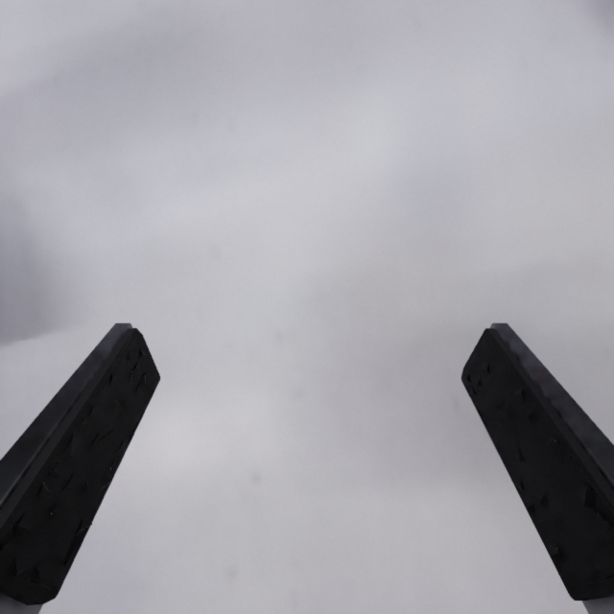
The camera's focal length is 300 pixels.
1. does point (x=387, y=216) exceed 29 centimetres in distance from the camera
No.
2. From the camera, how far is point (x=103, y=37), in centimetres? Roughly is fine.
It's 22 centimetres away.
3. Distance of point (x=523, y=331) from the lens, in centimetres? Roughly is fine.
Estimated at 18 centimetres.
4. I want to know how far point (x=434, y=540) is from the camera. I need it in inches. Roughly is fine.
Around 7 inches.
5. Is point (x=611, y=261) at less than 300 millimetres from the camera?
Yes.
